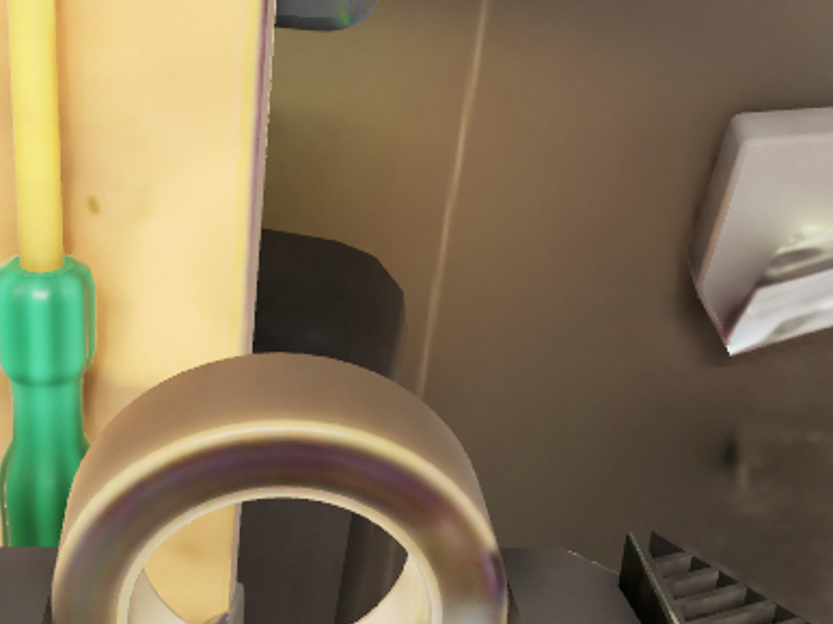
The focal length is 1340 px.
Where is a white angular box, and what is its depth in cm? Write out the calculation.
Position in the image: (769, 229)
Edge pixels: (802, 110), (817, 329)
Span in pixels = sqrt((817 - 802)^2 + (329 - 110)^2) = 220 px
Physical span ≈ 12.3 cm
Depth = focal length * physical span / span in pixels = 1340 * 12.3 / 220 = 74.9 cm
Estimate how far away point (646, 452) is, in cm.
86.1
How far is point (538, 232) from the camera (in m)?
0.813
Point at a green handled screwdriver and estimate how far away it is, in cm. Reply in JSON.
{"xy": [31, 476], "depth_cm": 30.4}
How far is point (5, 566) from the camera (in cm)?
16.8
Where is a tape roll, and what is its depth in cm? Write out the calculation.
Position in the image: (160, 465)
Edge pixels: (53, 572), (504, 572)
Span in pixels = 504 - 53 = 451 px
Physical span ≈ 5.4 cm
Depth = focal length * physical span / span in pixels = 1340 * 5.4 / 451 = 16.0 cm
